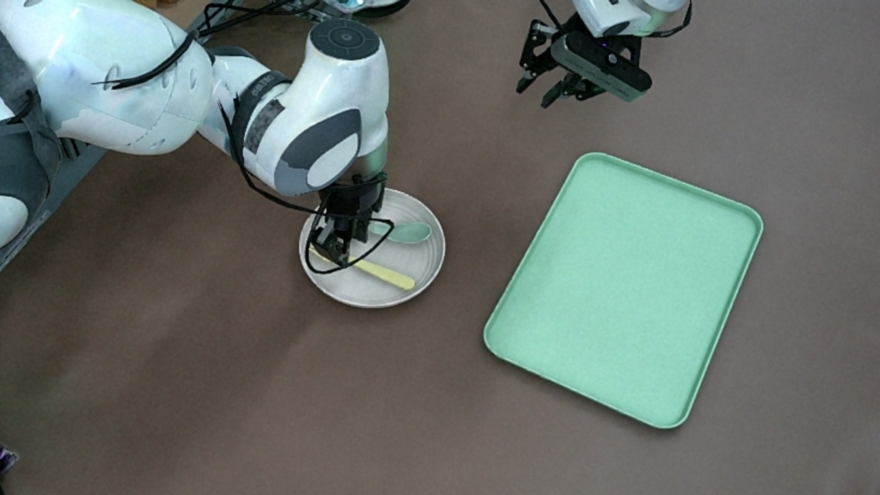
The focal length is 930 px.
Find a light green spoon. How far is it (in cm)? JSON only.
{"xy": [397, 235], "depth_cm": 129.3}
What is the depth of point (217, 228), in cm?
132.5
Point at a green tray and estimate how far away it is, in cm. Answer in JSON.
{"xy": [628, 288], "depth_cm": 123.6}
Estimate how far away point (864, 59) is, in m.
1.439
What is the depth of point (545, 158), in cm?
136.5
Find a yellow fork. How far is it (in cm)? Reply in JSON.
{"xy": [371, 269], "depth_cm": 125.4}
